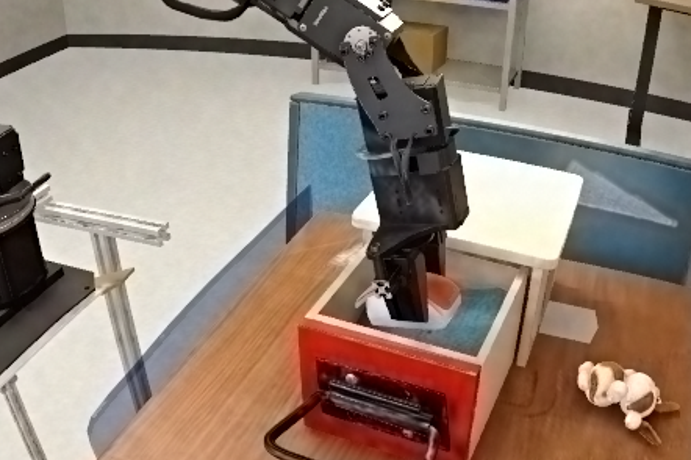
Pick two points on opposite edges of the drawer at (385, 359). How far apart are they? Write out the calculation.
Physical span ≈ 14.1 cm
Endpoints: (297, 333), (498, 393)
Span in the image = √((498 − 297)² + (393 − 333)²) = 210 px
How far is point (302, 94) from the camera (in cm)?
81.7
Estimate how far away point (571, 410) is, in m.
0.497
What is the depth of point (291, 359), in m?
0.531
